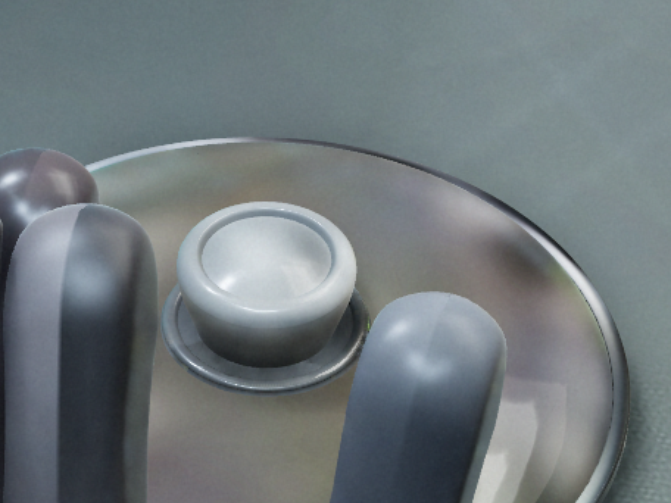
* **sensor-to-point at [496, 280] distance:** 23.4in
* **the point at [486, 106] z distance from camera:** 25.7in
* **distance camera to the point at [84, 86]:** 25.7in
* **camera range to the point at [465, 290]:** 23.3in
* **d(the point at [465, 290], the point at [174, 378]):** 2.1in
